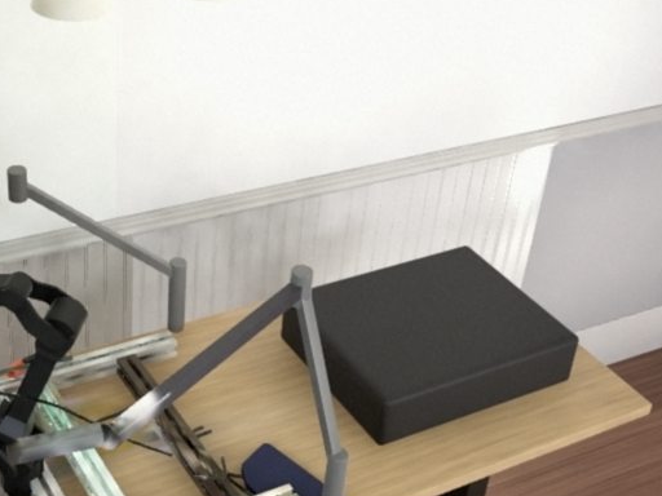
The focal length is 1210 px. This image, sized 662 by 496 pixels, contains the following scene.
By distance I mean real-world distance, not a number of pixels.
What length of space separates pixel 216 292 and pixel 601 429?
3.204 feet

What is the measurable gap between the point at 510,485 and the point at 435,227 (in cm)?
77.9

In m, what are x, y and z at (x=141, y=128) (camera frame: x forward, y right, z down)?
(2.473, -0.388, -0.245)

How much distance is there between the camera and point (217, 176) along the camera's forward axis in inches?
103.99

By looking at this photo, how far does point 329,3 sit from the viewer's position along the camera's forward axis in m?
2.553

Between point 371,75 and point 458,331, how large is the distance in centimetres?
71.0

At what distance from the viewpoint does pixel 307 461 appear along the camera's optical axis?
2102 mm

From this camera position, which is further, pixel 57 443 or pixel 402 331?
pixel 402 331

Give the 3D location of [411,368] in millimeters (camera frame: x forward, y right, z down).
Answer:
(2173, 145, 217)

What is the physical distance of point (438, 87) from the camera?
2841 millimetres

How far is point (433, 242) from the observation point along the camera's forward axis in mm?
3124

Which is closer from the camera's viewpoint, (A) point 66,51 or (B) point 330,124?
(A) point 66,51

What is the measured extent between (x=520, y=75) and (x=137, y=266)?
103.9 cm

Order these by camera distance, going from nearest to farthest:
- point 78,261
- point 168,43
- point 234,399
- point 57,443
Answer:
point 57,443 < point 234,399 < point 168,43 < point 78,261

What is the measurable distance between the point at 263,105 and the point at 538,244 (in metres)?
1.075

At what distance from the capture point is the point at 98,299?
2654 mm

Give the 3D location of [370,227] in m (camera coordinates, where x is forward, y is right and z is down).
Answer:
(2.977, 0.096, -0.049)

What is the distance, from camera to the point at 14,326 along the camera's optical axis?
257.4 cm

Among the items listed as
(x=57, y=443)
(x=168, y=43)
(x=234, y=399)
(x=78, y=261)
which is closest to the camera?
(x=57, y=443)

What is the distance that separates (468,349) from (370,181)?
0.735m

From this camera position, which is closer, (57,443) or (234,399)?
(57,443)

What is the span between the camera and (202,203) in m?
2.649

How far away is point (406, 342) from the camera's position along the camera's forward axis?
7.337 feet
